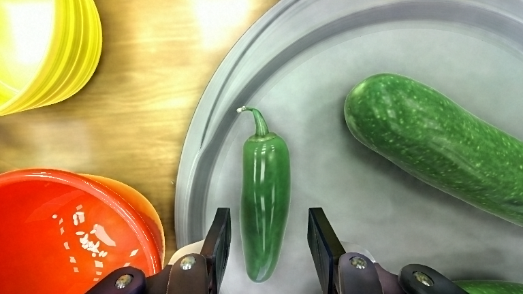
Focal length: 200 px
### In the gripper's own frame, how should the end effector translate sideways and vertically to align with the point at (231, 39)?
To line the gripper up with the point at (231, 39) in its own frame, it should move 24 mm left and 110 mm up.

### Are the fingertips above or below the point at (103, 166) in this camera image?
In the camera image, the fingertips are below the point at (103, 166).

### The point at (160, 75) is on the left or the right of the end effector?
It's left for the point at (160, 75).

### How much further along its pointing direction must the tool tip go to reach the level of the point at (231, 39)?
Estimated 44 mm.

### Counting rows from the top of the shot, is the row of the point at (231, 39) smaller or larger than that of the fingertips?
The row number is smaller for the point at (231, 39).

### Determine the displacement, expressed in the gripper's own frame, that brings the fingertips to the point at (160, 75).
Move the gripper 74 mm left, 87 mm up and 42 mm forward.

